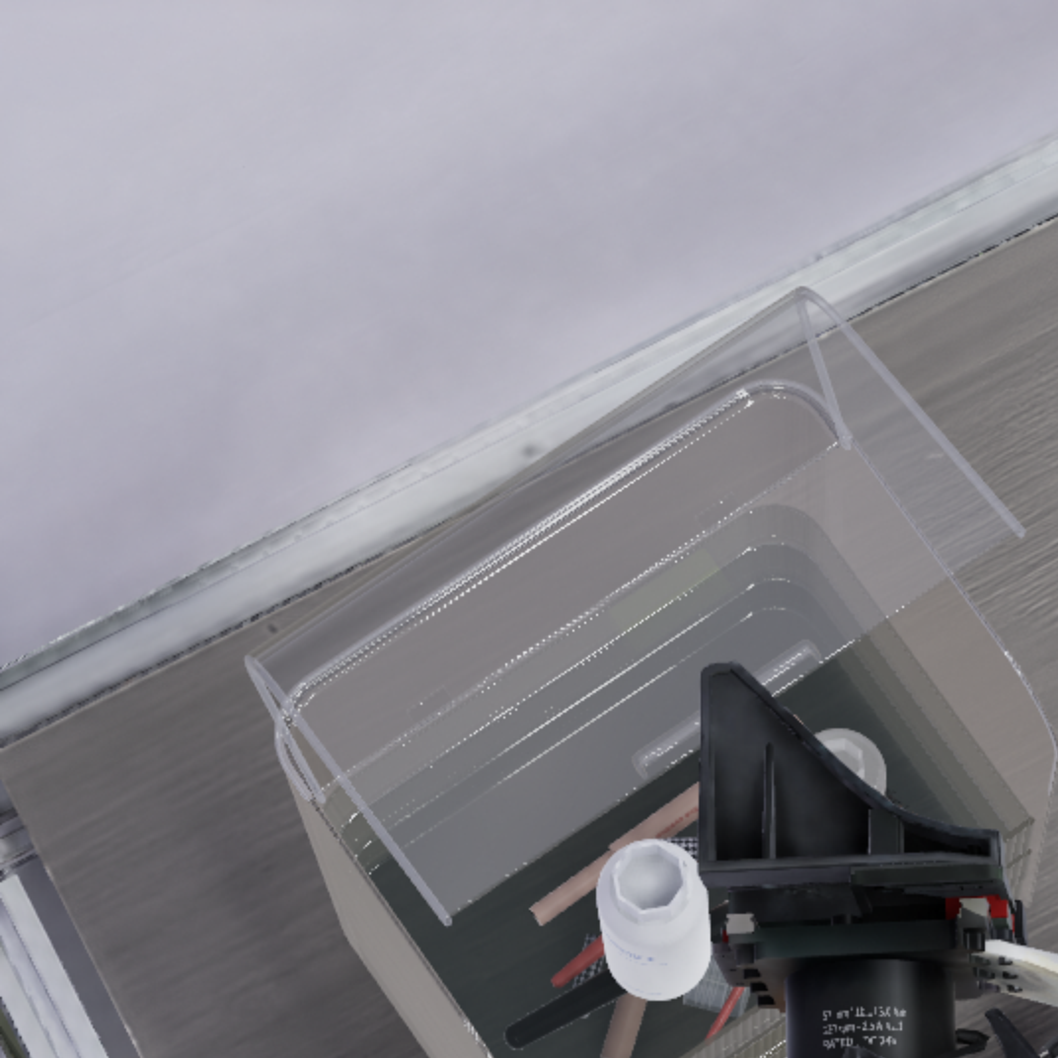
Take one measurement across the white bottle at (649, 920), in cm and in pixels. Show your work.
True size: about 4.2 cm
Edges: (602, 928), (708, 911)
Size in the image = sqrt((708 - 602)^2 + (928 - 911)^2) = 107 px
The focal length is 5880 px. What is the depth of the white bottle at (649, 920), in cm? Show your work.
Distance = focal length * true size / size in the image = 5880 * 4.2 / 107 = 230.8 cm
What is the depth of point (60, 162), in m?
2.043
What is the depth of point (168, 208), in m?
2.138
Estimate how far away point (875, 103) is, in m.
2.443
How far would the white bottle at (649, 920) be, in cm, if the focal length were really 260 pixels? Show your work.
Distance = focal length * true size / size in the image = 260 * 4.2 / 107 = 10.2 cm
